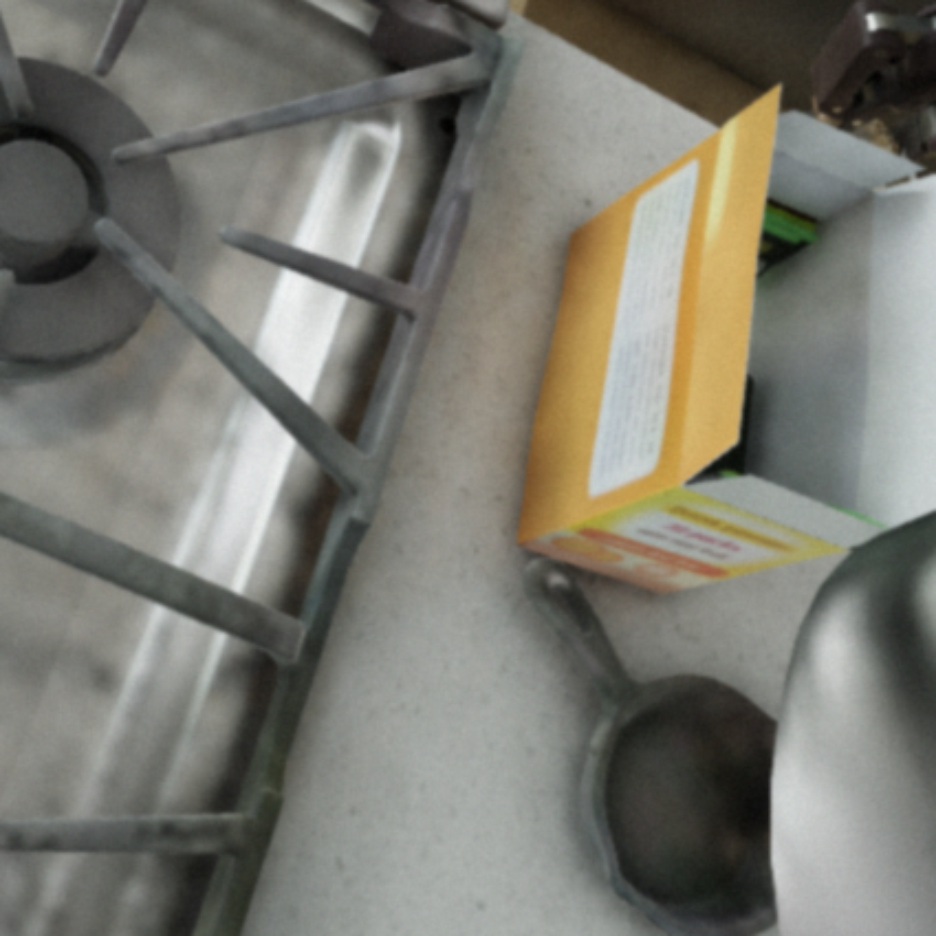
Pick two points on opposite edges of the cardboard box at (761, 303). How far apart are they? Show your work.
Physical span ≈ 16.8 cm
Edge pixels: (723, 578), (788, 112)
Apparent span = sqrt((788 - 723)^2 + (578 - 112)^2) = 471 px
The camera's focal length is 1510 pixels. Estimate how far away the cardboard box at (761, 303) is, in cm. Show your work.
Distance from the camera = focal length * physical span / apparent span = 1510 * 16.8 / 471 = 53.9 cm
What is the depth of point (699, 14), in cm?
91.0
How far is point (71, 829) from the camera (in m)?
0.447
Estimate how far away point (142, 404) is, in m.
0.572
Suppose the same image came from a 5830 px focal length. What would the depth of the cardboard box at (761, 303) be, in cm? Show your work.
Distance from the camera = focal length * physical span / apparent span = 5830 * 16.8 / 471 = 207.9 cm
